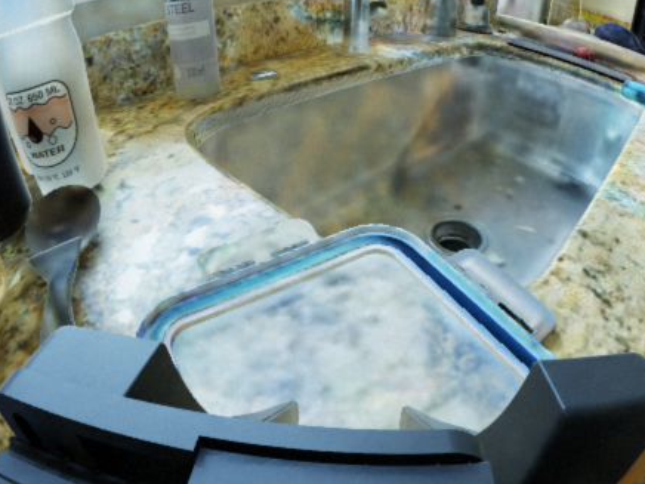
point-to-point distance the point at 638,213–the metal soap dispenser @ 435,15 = 68 centimetres
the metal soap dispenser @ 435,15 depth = 77 centimetres
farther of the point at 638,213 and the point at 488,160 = the point at 488,160
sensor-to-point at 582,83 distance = 68 centimetres
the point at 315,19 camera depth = 65 centimetres
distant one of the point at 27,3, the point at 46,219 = the point at 46,219
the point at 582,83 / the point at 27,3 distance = 91 centimetres
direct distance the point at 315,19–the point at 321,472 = 74 centimetres
